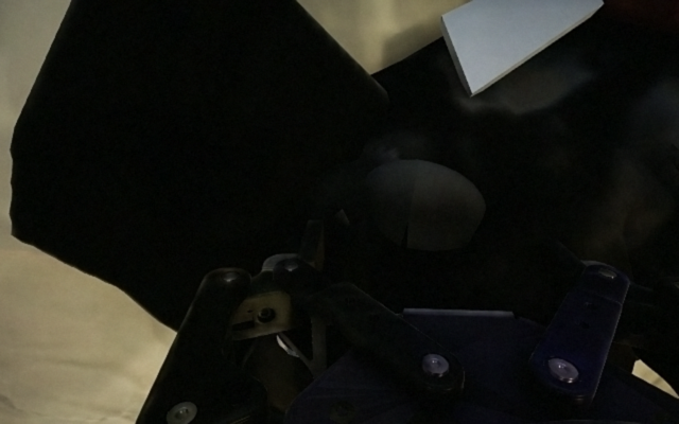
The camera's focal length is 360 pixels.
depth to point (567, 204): 0.154 metres
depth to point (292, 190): 0.163 metres
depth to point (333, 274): 0.180 metres
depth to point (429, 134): 0.167 metres
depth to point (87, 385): 0.290 metres
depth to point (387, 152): 0.168 metres
